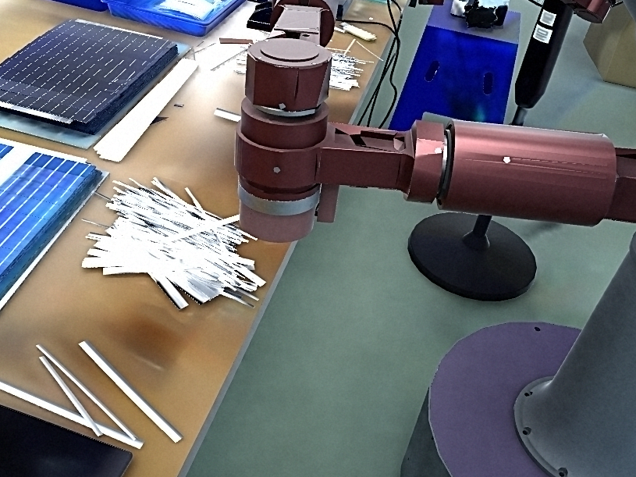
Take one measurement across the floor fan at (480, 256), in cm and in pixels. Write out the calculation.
Actual size ≈ 37.2 cm
Edge pixels: (408, 249), (536, 263)
Apparent size = √((536 - 408)² + (263 - 249)²) = 129 px
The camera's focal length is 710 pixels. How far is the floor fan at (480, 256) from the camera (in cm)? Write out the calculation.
Depth = focal length × actual size / apparent size = 710 × 37.2 / 129 = 204.7 cm
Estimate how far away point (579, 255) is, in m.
2.17
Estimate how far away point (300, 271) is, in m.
1.99
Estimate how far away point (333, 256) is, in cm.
205.2
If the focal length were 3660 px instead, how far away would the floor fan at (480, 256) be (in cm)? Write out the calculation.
Depth = focal length × actual size / apparent size = 3660 × 37.2 / 129 = 1055.4 cm
